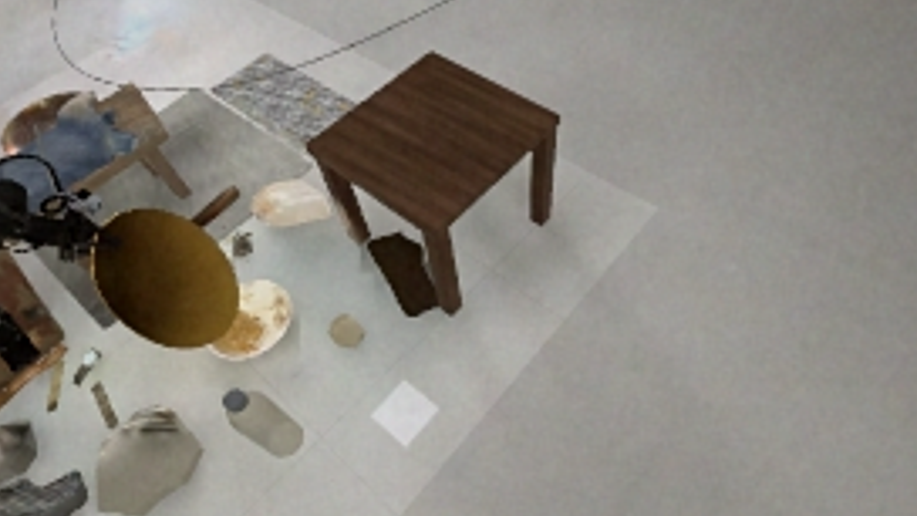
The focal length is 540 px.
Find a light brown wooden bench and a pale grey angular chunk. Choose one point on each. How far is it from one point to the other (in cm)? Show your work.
Light brown wooden bench: pixel (129, 99), depth ~ 151.8 cm
Pale grey angular chunk: pixel (123, 480), depth ~ 117.1 cm
Offset in the image plane ~ 97.7 cm
Depth offset = 151.8 - 117.1 = 34.7 cm
Straight-line distance = sqrt(offset in the image plane**2 + depth offset**2) = sqrt(97.7**2 + 34.7**2) = 103.7 cm
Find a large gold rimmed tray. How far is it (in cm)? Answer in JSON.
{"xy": [156, 298], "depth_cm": 112.8}
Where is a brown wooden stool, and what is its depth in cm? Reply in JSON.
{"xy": [412, 129], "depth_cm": 124.0}
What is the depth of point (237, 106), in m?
1.891
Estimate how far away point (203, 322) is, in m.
1.205
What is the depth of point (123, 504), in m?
1.157
